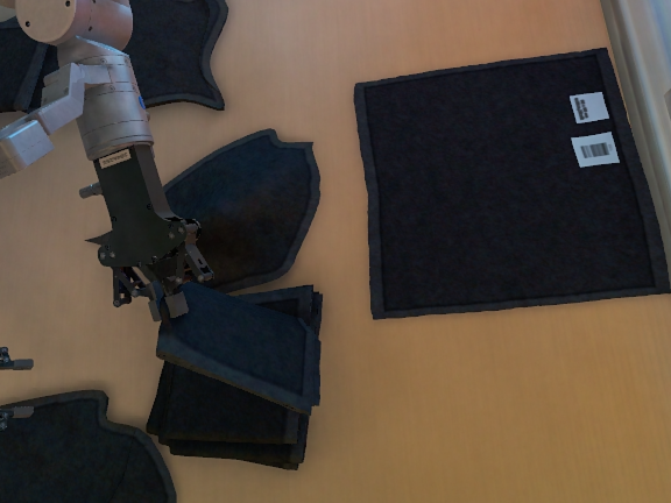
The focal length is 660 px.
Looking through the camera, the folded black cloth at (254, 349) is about 589 millimeters away.
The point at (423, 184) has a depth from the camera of 775 millimeters.
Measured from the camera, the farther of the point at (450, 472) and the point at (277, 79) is the point at (277, 79).
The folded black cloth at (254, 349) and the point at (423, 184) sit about 306 millimeters from each other.
